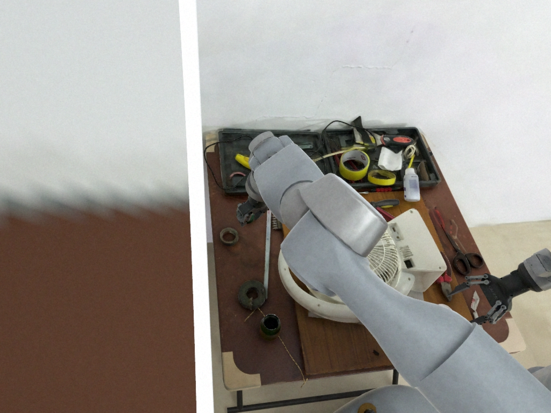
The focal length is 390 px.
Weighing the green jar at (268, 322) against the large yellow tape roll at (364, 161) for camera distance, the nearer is the green jar.
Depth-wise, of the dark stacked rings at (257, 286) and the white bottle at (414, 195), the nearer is the dark stacked rings.
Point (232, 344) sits 0.900 m from the camera.
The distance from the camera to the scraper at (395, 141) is 1.298 m.
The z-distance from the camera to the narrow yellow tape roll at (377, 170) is 1.241 m.
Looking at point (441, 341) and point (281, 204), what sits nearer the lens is point (441, 341).
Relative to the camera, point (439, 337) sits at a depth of 0.362 m.
